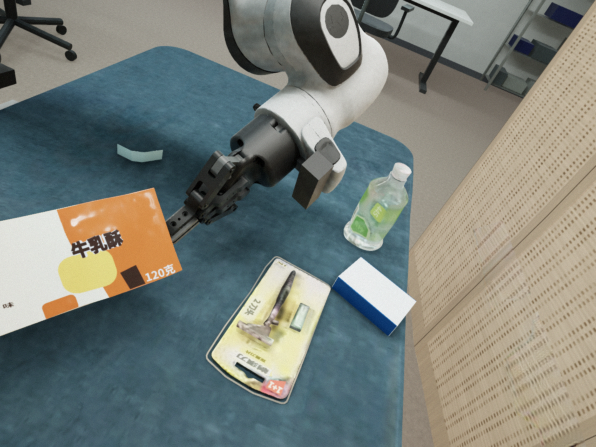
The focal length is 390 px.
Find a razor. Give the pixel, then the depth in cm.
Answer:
(292, 295), 51.5 cm

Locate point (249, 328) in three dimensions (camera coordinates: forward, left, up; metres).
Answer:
(0.443, 0.056, -0.121)

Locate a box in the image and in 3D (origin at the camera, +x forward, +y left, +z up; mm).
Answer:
(64,255), at (327, 198, -27)

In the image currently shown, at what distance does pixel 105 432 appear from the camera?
340 mm

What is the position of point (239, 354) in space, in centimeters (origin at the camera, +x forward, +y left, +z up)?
(42.9, 6.5, -14.6)

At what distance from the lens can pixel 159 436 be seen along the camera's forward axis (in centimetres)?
35.0

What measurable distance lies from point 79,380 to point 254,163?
0.897ft

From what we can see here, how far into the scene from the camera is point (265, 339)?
440 mm

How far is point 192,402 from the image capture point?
0.380m

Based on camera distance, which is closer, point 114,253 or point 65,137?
point 114,253

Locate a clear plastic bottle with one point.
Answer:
(376, 219)

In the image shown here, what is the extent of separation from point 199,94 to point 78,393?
670 millimetres

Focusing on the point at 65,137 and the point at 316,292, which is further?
the point at 65,137

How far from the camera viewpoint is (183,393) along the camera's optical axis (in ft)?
1.260

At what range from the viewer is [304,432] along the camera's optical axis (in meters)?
0.394

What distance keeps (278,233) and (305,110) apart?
0.738 feet

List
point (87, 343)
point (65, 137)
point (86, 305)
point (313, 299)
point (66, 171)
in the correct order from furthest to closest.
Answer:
point (65, 137), point (66, 171), point (313, 299), point (86, 305), point (87, 343)

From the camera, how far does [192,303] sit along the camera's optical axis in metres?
0.462

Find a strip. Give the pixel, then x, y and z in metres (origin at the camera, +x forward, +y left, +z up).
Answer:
(125, 152), at (0.615, 0.275, 0.112)

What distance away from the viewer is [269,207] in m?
0.643

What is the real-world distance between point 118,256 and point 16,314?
0.282 feet
